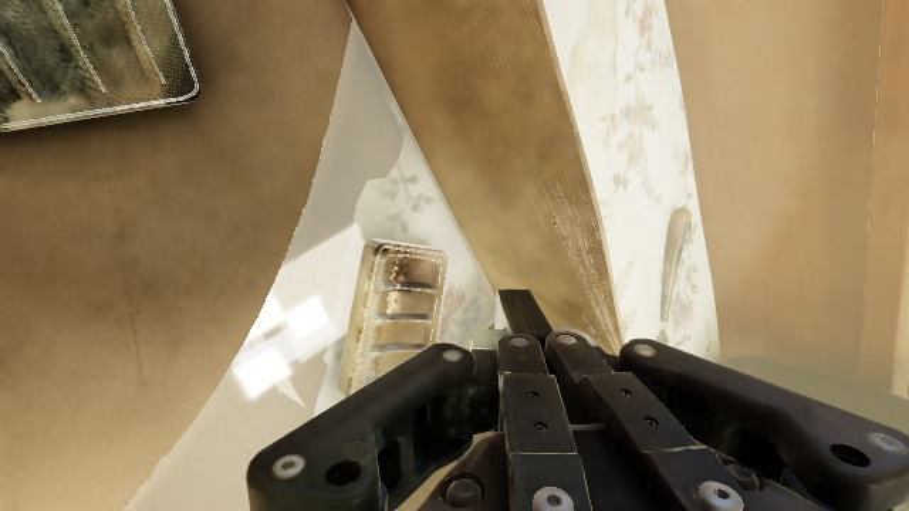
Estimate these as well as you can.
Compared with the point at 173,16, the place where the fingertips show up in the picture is lower.
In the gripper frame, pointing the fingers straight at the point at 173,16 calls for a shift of 10.2cm left and 9.7cm up.
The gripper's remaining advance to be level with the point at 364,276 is 3.6cm.
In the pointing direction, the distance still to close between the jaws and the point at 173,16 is 0.5cm.
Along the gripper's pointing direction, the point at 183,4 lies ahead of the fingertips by 2.4cm.
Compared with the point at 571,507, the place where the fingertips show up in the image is higher.
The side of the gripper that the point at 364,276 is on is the left.
